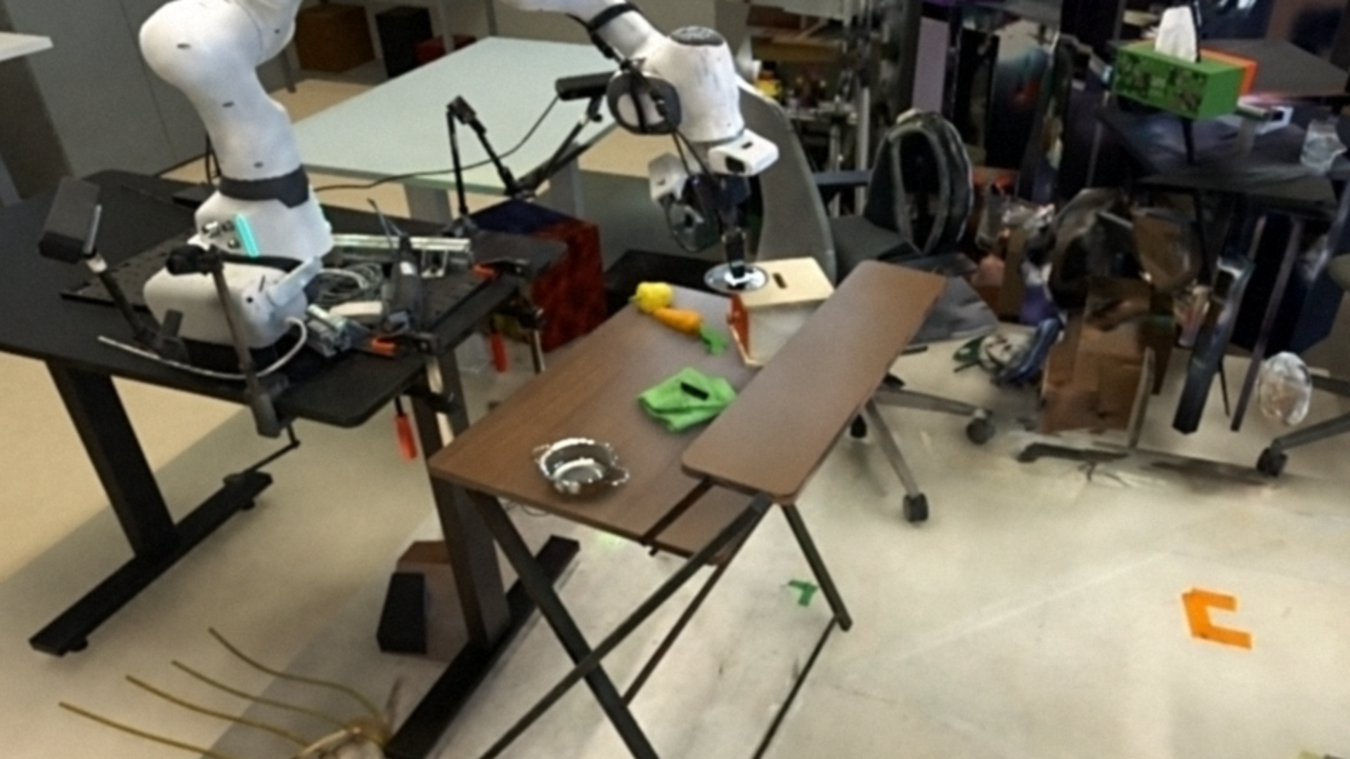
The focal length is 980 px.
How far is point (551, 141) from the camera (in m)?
2.388
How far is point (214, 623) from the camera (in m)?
2.050
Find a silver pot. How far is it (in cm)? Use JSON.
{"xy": [590, 457], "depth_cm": 135.5}
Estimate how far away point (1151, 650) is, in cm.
203.8
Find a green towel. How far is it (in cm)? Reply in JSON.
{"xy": [708, 400], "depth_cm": 144.6}
